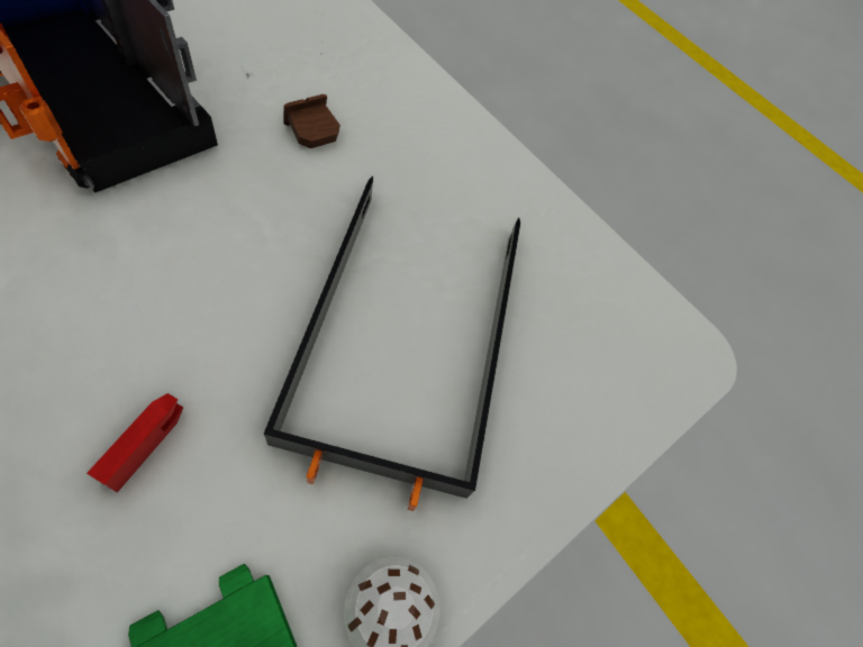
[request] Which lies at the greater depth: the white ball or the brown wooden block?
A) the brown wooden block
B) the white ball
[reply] A
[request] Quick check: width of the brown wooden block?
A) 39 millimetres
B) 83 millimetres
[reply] A
